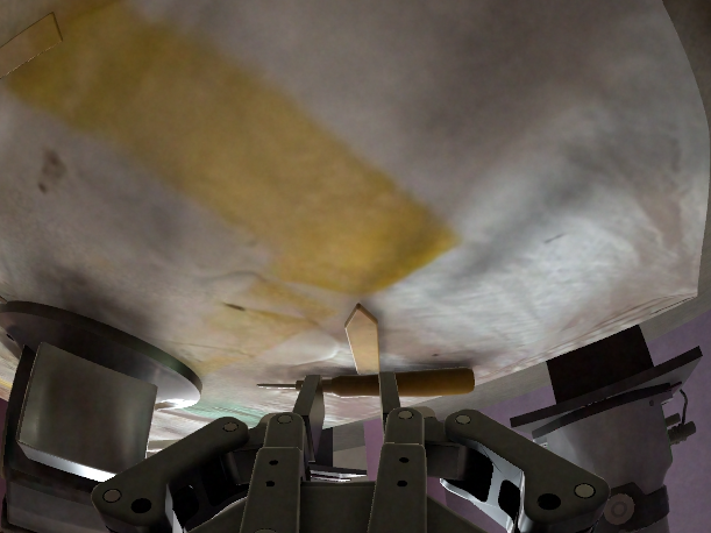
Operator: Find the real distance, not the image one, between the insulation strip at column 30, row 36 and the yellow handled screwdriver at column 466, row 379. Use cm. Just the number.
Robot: 24.1
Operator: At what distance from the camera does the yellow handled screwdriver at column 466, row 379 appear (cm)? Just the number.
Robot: 20.2
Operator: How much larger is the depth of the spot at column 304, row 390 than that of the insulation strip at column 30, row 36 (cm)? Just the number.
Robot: 9.2
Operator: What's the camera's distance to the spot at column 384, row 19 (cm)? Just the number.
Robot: 6.2
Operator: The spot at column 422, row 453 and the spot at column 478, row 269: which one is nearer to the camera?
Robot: spot at column 422, row 453
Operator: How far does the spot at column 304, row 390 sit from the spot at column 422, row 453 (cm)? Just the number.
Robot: 6.9
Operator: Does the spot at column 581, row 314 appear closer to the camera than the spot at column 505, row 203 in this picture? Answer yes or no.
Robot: no
